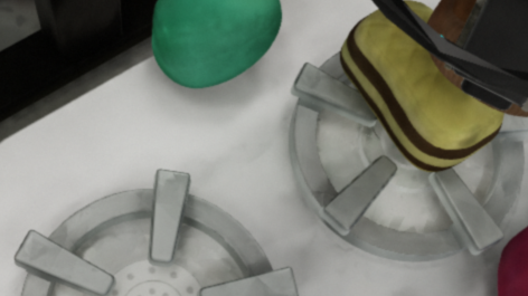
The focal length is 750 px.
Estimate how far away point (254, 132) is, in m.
0.42
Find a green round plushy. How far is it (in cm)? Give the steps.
Location: (219, 37)
Edge pixels: (152, 27), (280, 27)
Span in the image = 280 − 152 = 128 px
Actual span ≈ 6.6 cm
Distance from the camera = focal length × actual span / span in the image = 750 × 6.6 / 128 = 38.7 cm
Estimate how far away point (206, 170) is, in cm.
40.9
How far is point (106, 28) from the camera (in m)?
0.85
